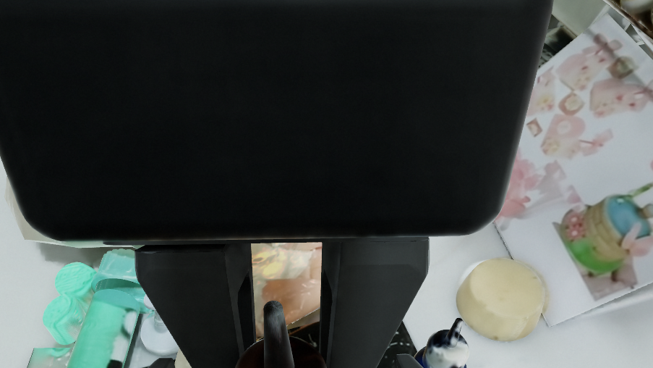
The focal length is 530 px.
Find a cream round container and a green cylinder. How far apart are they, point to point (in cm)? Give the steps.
Cream round container: pixel (512, 309), depth ≈ 39.0 cm
Green cylinder: pixel (115, 335), depth ≈ 37.1 cm
Offset across the image ≈ 28.4 cm
Depth offset = 39.0 - 37.1 = 1.9 cm
Straight-line distance = √(offset across the image² + depth offset²) = √(28.4² + 1.9²) = 28.5 cm
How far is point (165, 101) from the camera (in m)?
0.038
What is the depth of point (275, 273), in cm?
41.3
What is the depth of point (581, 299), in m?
0.406
